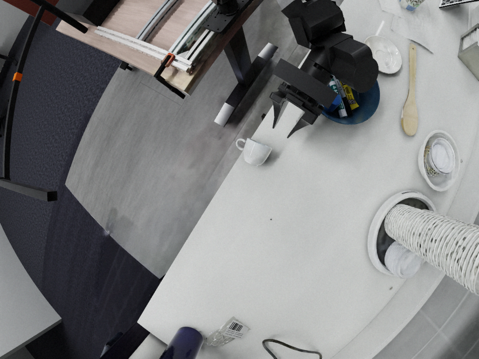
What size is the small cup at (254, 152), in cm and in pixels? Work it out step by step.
Actual size ≈ 7.7 cm
Edges: (235, 143), (266, 158)
Size in pixels = √((266 − 235)² + (158 − 143)²) = 34 px
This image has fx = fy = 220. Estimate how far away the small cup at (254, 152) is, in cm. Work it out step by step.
Distance = focal length × actual size ÷ size in pixels = 220 × 7.7 ÷ 34 = 49.8 cm
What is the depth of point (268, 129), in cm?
50.3
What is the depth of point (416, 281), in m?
0.41
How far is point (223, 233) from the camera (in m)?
0.53
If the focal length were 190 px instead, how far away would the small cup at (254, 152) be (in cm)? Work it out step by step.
Distance = focal length × actual size ÷ size in pixels = 190 × 7.7 ÷ 34 = 43.0 cm
